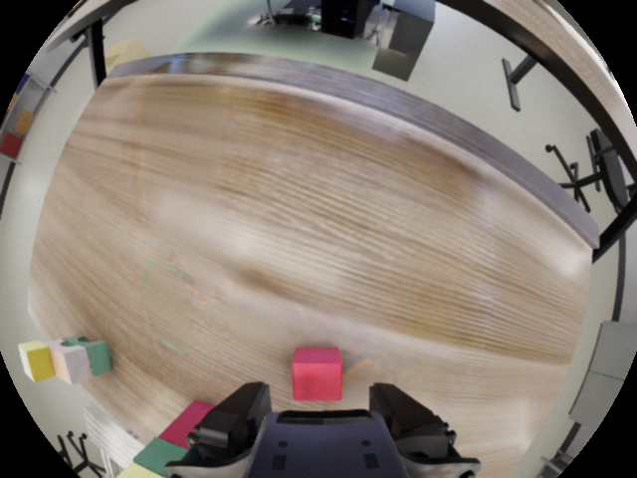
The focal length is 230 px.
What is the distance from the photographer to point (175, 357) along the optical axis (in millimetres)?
152

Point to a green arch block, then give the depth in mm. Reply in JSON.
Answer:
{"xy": [103, 359], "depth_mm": 135}

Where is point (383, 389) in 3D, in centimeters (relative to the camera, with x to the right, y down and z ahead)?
(3.1, 7.2, 9.2)

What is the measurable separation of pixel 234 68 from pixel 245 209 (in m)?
0.155

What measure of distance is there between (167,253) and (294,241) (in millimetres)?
106

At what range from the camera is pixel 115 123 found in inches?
7.11

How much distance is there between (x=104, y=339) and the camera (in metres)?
0.150

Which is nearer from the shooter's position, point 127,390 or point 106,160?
point 127,390

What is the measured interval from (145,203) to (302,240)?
0.484ft

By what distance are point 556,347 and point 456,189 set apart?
0.798 ft

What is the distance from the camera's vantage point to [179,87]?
18.5 cm

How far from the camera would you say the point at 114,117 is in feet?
0.598

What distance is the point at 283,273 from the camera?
162 millimetres

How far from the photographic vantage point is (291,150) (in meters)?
0.174

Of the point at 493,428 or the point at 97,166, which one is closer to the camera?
the point at 493,428

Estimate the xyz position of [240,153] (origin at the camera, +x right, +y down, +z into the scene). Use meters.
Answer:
(-0.063, -0.069, 0.173)

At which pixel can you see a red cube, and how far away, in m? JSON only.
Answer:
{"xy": [324, 377], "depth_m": 0.124}

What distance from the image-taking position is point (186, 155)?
17.3 cm
